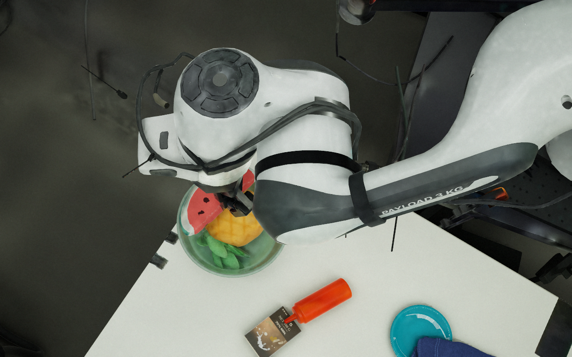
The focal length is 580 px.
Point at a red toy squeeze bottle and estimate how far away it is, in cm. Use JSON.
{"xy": [325, 298], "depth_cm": 88.7}
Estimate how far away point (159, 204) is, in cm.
173.2
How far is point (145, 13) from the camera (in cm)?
194.1
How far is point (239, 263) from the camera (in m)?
0.884
